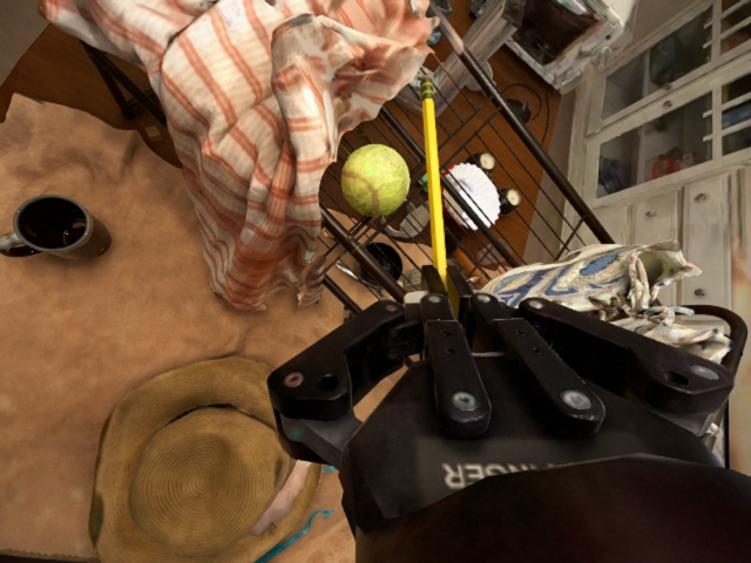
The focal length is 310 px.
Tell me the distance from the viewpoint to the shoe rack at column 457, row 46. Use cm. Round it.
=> 38 cm
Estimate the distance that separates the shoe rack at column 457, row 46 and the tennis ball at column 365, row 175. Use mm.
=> 259 mm
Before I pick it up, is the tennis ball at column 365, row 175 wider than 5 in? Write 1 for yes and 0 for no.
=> 0
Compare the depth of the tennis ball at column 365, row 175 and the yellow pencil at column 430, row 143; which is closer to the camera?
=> the yellow pencil
